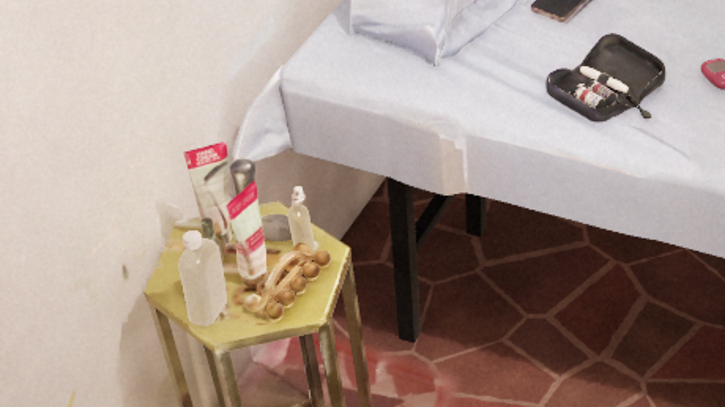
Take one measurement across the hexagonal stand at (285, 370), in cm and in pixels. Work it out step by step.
True span ≈ 36.2 cm
Edges: (173, 387), (365, 359)
Span in pixels = √((365 − 173)² + (387 − 359)²) = 194 px
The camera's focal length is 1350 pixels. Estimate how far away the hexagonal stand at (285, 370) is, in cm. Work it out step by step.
Distance from the camera = focal length × true span ÷ span in pixels = 1350 × 36.2 ÷ 194 = 251.9 cm
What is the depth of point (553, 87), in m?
2.391
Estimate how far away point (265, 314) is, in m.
2.294
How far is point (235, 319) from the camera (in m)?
2.286
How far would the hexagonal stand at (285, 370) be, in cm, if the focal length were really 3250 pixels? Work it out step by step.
Distance from the camera = focal length × true span ÷ span in pixels = 3250 × 36.2 ÷ 194 = 606.4 cm
